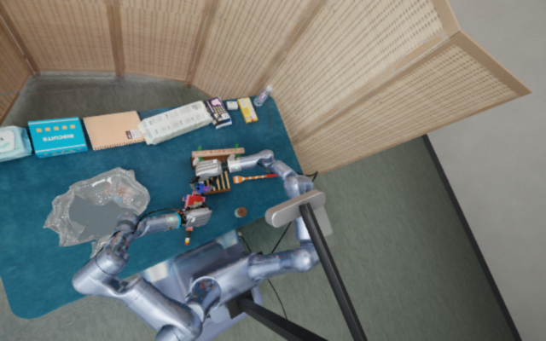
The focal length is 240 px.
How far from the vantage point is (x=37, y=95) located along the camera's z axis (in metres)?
1.64

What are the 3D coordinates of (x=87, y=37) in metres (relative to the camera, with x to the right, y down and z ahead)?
(-1.138, -0.814, 1.501)

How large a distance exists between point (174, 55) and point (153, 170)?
105.0 centimetres

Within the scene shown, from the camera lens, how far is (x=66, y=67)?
1.68 m

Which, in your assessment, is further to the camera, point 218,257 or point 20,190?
point 218,257

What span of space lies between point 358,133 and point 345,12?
617 millimetres

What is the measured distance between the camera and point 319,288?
2248mm

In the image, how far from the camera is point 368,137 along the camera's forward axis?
1.46 metres

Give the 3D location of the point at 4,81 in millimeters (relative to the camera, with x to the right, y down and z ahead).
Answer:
(-1531, -509, 1397)

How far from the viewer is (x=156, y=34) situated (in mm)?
1576

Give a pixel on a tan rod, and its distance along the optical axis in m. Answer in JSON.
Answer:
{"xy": [204, 153], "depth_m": 1.097}

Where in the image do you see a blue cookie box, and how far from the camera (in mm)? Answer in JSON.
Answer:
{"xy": [49, 134], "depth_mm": 974}

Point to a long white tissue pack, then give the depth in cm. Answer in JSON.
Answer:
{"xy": [153, 133], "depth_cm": 113.4}

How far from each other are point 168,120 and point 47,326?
1.38m

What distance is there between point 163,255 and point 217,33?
135.8 cm

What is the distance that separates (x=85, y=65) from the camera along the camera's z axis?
1705 mm

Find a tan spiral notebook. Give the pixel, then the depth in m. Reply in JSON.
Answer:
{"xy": [114, 130], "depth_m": 1.119}

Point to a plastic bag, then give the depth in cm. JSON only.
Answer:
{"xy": [101, 205], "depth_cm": 100.3}

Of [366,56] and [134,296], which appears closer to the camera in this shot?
[134,296]

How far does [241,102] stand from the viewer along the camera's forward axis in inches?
57.84

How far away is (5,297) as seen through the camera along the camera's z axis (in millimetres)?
1339

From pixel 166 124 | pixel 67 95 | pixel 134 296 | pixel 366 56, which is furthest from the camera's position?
pixel 67 95
